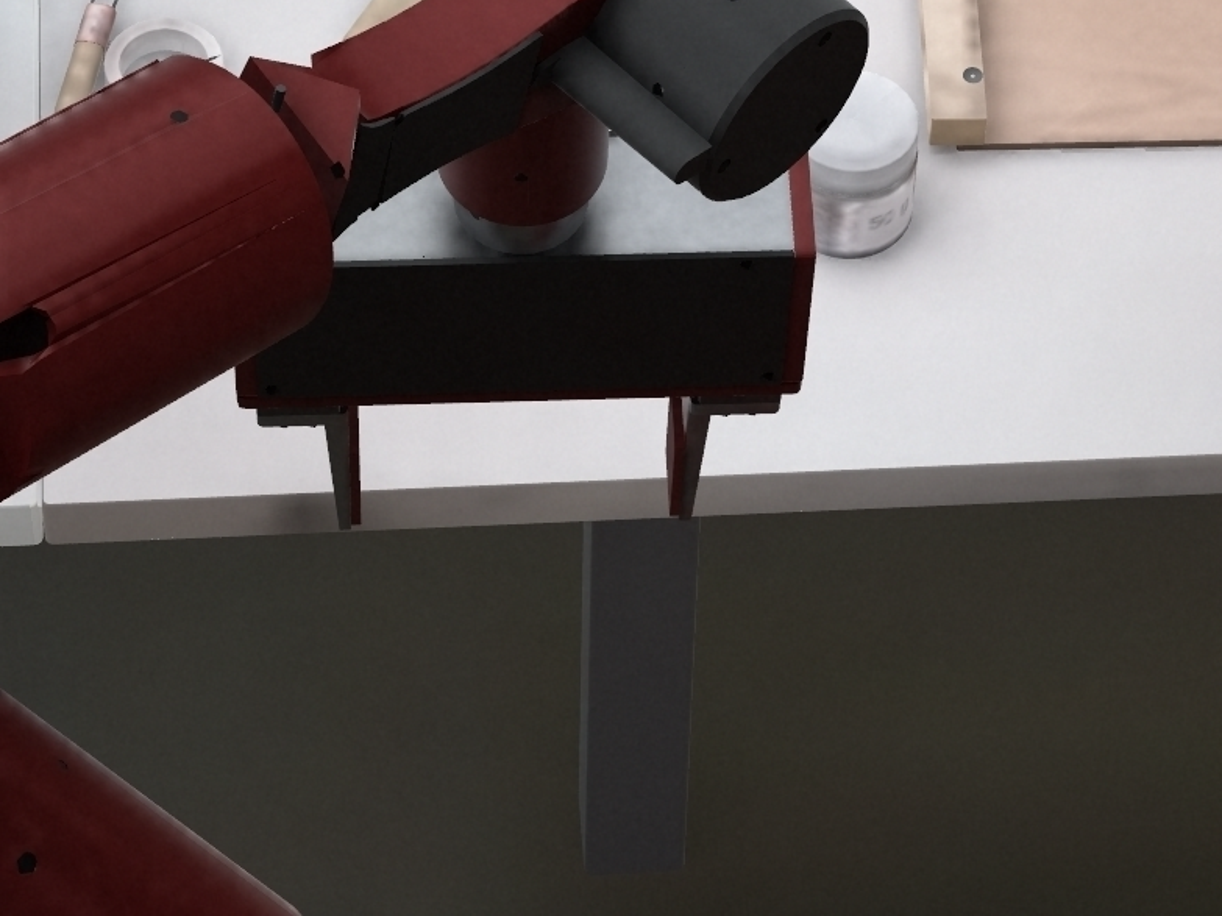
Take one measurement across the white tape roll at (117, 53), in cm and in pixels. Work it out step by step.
Actual span ≈ 4.2 cm
Edge pixels: (106, 55), (215, 38)
Apparent span = √((215 - 106)² + (55 - 38)²) = 110 px
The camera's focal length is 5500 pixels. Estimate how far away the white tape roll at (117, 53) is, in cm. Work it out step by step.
Depth = focal length · actual span / apparent span = 5500 · 4.2 / 110 = 210.0 cm
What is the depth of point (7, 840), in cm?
125.9
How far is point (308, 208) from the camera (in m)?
1.26
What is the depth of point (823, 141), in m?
2.02
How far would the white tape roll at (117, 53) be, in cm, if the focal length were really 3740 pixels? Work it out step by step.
Depth = focal length · actual span / apparent span = 3740 · 4.2 / 110 = 142.8 cm
